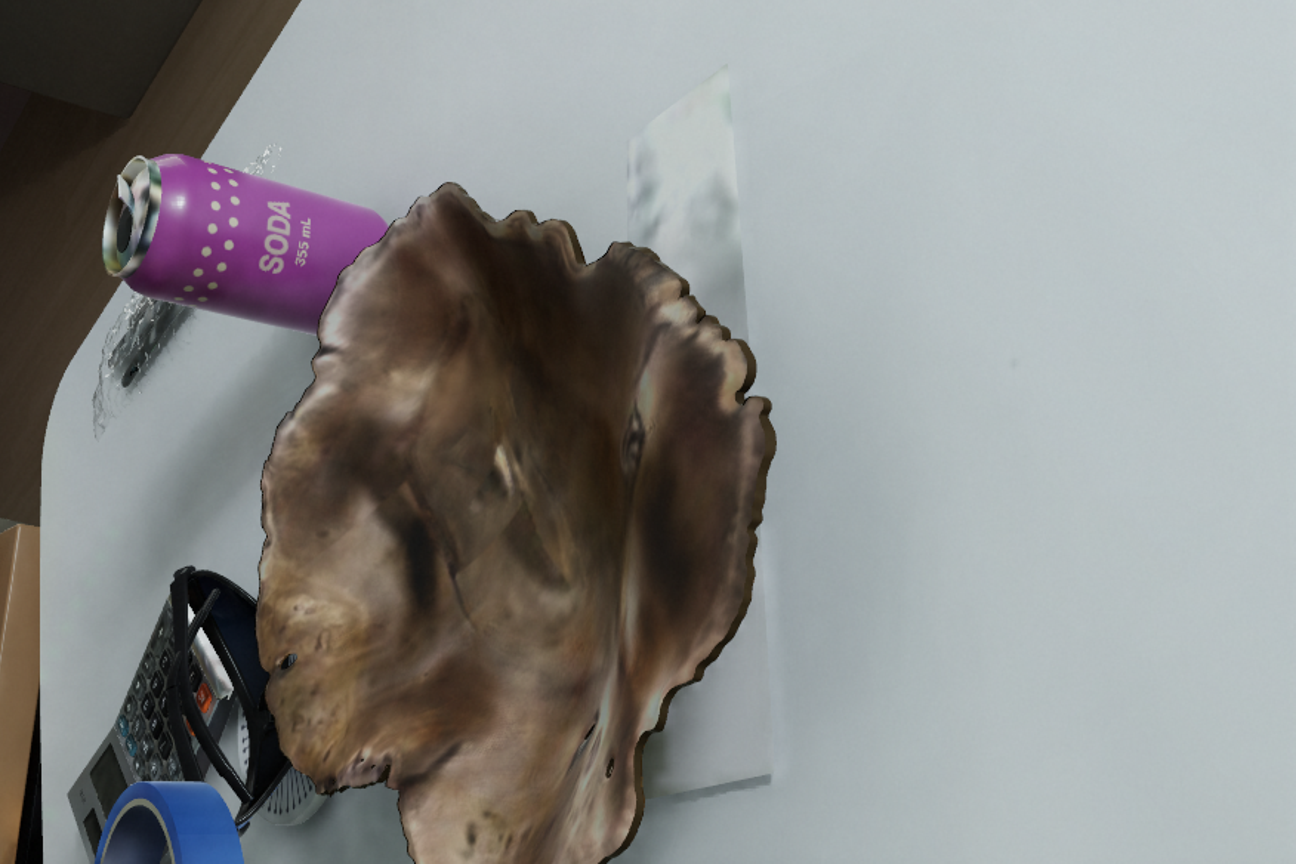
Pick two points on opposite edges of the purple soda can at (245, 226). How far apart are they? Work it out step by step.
Physical span ≈ 6.5 cm
Edge pixels: (220, 313), (260, 176)
Apparent span = √((260 − 220)² + (313 − 176)²) = 143 px
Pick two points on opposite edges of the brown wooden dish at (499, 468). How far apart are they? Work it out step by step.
Physical span ≈ 21.0 cm
Edge pixels: (403, 832), (604, 254)
Apparent span = √((604 − 403)² + (832 − 254)²) = 612 px
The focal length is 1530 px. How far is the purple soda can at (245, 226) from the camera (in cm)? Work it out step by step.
Depth = focal length × physical span / apparent span = 1530 × 6.5 / 143 = 69.5 cm
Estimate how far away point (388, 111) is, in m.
0.76
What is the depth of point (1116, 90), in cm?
41.0
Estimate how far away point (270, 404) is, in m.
0.81
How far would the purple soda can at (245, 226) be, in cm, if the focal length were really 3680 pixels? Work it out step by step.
Depth = focal length × physical span / apparent span = 3680 × 6.5 / 143 = 167.3 cm
